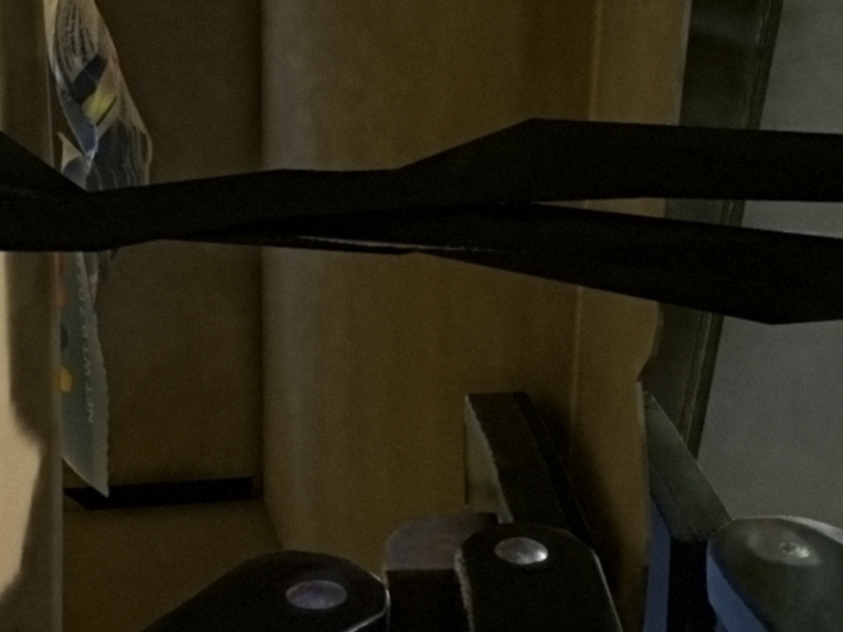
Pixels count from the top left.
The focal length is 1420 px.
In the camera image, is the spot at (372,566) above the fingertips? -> No
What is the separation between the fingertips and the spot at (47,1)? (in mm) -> 155 mm
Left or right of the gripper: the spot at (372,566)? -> Left
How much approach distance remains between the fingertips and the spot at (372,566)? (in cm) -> 6.7 cm
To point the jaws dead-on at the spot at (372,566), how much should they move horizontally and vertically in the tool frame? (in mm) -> Left 16 mm / down 48 mm
